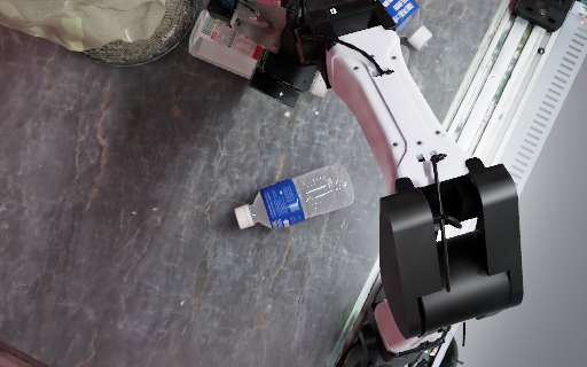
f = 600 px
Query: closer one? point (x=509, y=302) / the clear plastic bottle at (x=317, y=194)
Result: Point (x=509, y=302)
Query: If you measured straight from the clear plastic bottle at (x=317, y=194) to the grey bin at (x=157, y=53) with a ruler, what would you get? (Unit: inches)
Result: 12.5 inches
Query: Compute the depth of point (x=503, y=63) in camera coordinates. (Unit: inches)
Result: 35.5 inches
